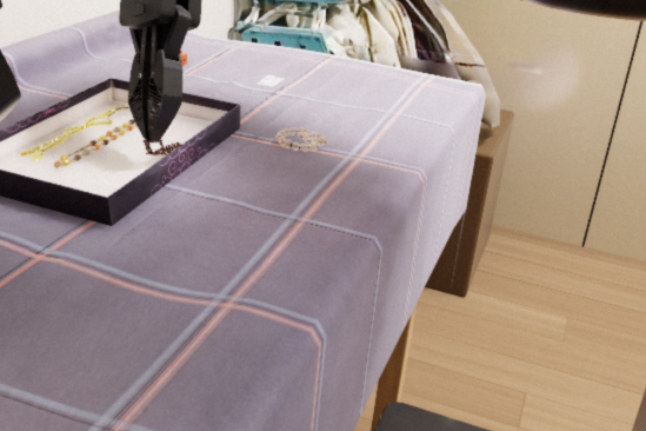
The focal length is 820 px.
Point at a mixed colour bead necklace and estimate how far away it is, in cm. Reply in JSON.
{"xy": [118, 130], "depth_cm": 99.0}
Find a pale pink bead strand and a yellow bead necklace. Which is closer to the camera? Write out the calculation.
Pale pink bead strand: pixel (319, 140), depth ≈ 101.0 cm
Yellow bead necklace: pixel (35, 152), depth ≈ 90.4 cm
Compare the depths: 90.4 < 101.0
Answer: yellow bead necklace
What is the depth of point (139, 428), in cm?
53.9
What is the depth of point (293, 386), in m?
0.61
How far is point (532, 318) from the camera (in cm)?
209.1
